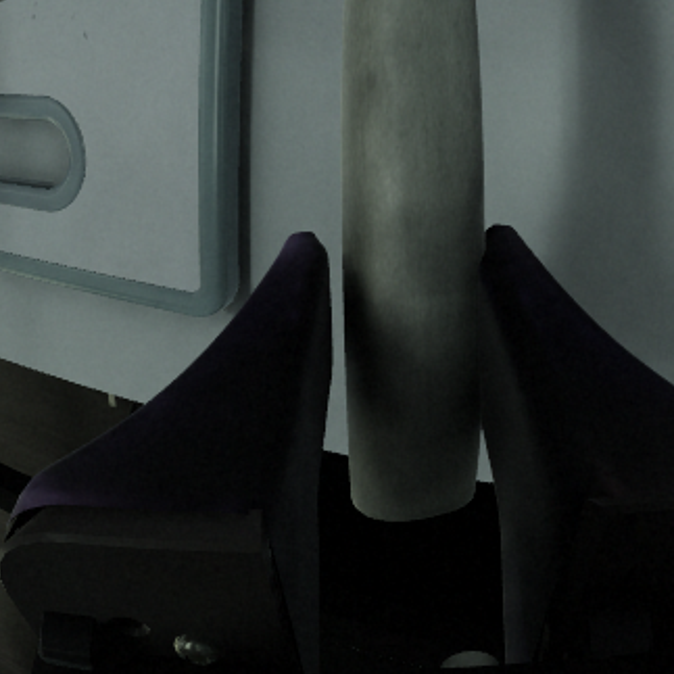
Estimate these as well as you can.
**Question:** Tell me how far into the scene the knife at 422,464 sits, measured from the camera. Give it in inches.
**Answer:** 4.5in, roughly.

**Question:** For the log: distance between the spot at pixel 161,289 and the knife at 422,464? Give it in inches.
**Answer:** About 6.1in.

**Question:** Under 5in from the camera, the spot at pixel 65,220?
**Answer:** no

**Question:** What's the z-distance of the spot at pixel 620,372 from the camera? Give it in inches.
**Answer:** Somewhere near 3.1in.

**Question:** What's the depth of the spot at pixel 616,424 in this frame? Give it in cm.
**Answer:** Depth: 6.7cm.

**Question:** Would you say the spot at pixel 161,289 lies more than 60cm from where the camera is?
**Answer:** no

